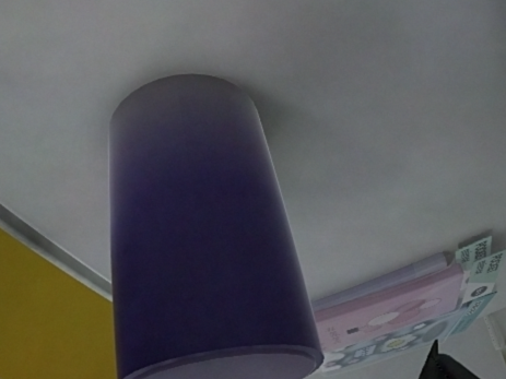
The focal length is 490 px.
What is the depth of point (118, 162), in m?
0.140
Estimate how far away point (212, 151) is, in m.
0.129
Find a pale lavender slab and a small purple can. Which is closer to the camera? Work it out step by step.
Pale lavender slab: pixel (428, 269), depth: about 27.3 cm
Small purple can: pixel (227, 267), depth: about 10.7 cm
Compare the depths: 10.7 < 27.3
Closer: small purple can
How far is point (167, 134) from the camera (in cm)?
13.3
